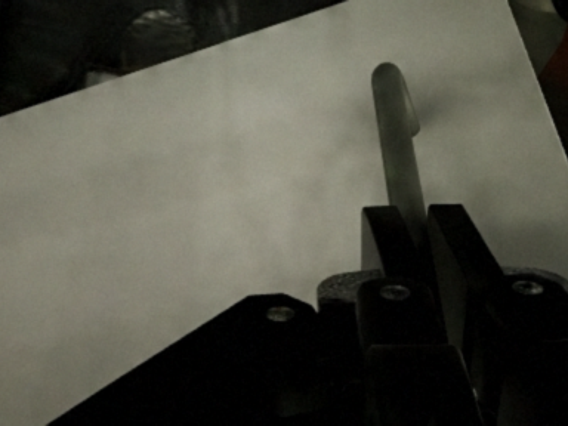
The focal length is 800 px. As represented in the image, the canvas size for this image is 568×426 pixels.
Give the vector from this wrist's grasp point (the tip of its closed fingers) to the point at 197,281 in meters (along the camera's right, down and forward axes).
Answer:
(-0.051, 0.011, 0.050)

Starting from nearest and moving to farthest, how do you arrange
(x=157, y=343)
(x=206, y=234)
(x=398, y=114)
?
(x=398, y=114)
(x=157, y=343)
(x=206, y=234)

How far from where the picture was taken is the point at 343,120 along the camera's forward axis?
24.3 cm

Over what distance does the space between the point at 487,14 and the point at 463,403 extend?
186 mm

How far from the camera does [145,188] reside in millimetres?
257

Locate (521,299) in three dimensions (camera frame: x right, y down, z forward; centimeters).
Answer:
(3.6, 1.3, 12.2)

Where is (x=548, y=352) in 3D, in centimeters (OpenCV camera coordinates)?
(3.4, 1.8, 10.2)

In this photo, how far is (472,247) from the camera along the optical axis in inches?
5.73

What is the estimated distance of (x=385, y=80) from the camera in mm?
201

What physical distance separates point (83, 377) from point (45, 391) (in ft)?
0.039

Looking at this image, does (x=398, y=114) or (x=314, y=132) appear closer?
(x=398, y=114)

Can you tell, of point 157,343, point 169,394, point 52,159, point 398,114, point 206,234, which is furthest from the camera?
point 52,159

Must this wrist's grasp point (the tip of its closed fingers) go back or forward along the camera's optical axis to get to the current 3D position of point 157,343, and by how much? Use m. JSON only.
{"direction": "forward", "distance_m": 0.040}

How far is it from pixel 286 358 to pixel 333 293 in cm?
2.5

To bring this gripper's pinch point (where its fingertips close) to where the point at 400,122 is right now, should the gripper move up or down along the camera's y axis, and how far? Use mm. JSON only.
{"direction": "up", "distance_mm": 29}

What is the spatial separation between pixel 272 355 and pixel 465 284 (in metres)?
0.041

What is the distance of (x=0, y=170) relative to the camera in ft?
0.966

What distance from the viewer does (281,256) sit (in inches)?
8.51

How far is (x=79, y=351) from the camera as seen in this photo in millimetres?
220

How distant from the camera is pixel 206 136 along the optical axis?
26.3cm

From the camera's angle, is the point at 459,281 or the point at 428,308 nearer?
the point at 428,308

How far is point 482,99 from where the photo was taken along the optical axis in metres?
0.227

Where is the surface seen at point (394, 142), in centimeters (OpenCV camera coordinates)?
(2.5, -1.6, 18.5)

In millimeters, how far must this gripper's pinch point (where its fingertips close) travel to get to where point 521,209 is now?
42

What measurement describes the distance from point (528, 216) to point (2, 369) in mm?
150

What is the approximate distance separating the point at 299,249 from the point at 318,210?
0.014 metres
